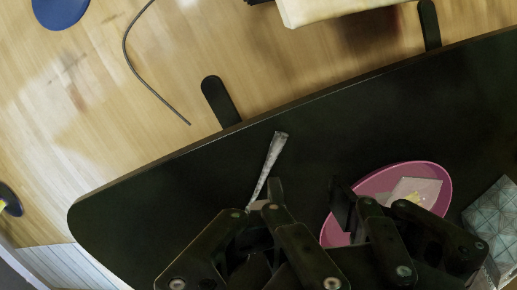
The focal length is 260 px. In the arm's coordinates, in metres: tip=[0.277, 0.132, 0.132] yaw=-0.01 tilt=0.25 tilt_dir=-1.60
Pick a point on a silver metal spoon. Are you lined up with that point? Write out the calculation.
Silver metal spoon: pixel (276, 142)
Going straight down, the gripper lands at: (287, 137)
Gap right in the picture: about -0.010 m
Gap up in the picture: about -0.005 m
Picture right, in the arm's axes = (cos(yaw), sin(yaw)) = (cos(-0.01), sin(-0.01)) = (1.000, -0.010)
Picture up, in the arm's axes = (-sin(yaw), cos(yaw)) = (0.010, 1.000)
Move = gap right * picture right + gap up * picture up = -0.010 * (1.000, -0.010) + (-0.005) * (0.010, 1.000) = (-0.010, -0.005) m
Goal = tip + move = (0.277, 0.132) + (-0.010, -0.005) = (0.267, 0.127) m
Distance to move = sqrt((-0.010)^2 + (-0.005)^2) = 0.011 m
Lined up (within 0.02 m)? 0.011 < 0.02, so yes
